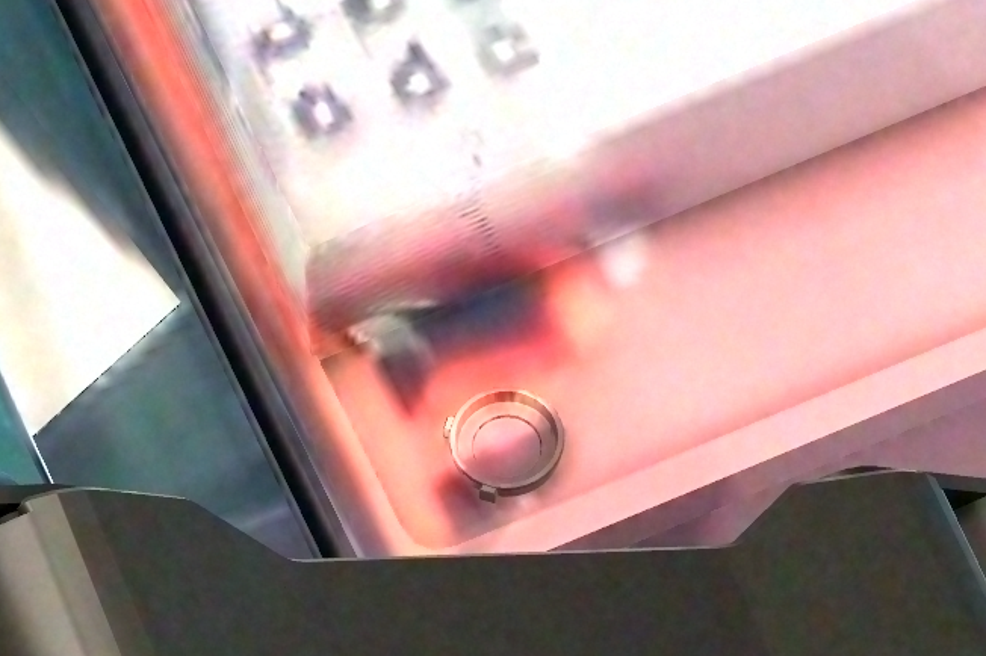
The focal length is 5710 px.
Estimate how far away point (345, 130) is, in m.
1.860
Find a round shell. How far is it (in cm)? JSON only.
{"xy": [496, 452], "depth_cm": 188.9}
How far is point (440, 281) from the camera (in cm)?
189.3
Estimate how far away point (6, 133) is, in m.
1.976
